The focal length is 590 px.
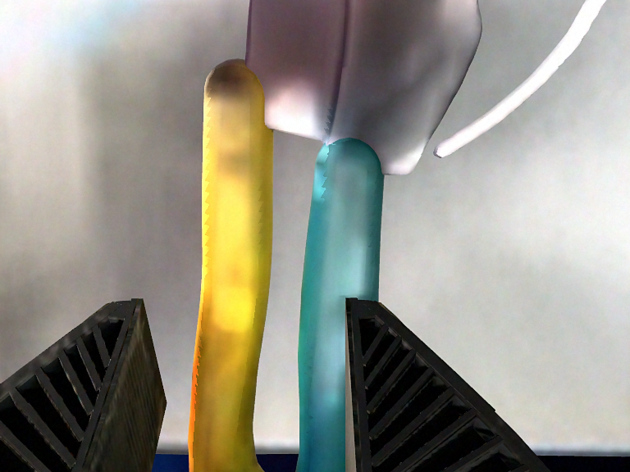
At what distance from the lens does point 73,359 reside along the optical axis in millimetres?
84

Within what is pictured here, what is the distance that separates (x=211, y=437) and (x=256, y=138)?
0.05m

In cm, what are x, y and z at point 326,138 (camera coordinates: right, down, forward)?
(0.2, -1.5, 9.3)

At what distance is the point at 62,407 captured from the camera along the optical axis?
7.4cm

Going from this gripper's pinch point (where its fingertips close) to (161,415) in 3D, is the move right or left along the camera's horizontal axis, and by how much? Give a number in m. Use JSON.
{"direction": "left", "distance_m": 0.021}

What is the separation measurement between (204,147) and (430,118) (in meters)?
0.04

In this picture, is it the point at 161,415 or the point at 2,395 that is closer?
the point at 2,395

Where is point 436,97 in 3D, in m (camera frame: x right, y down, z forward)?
(0.018, -0.021, 0.090)

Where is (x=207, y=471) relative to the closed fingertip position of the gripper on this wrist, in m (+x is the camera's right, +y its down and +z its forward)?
(-0.013, 0.021, 0.001)

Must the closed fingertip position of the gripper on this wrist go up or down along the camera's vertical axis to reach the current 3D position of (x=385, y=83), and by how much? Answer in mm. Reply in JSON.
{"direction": "up", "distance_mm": 41}

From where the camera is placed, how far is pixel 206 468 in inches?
3.90

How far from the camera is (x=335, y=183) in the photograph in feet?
0.29

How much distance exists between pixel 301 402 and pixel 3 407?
0.146 feet

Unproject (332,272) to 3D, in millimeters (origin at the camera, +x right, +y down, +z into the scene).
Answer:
(3, 6, 91)

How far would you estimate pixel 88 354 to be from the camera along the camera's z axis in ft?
0.27

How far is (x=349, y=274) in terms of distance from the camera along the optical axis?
91mm

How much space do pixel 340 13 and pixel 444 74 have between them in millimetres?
18

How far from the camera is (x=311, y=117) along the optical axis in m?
0.09

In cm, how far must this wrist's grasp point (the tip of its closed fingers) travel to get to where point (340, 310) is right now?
1.3

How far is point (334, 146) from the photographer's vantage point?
0.09 m

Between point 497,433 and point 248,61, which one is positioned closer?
point 497,433

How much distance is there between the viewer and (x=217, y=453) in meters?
0.10

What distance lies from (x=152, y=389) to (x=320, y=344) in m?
0.03
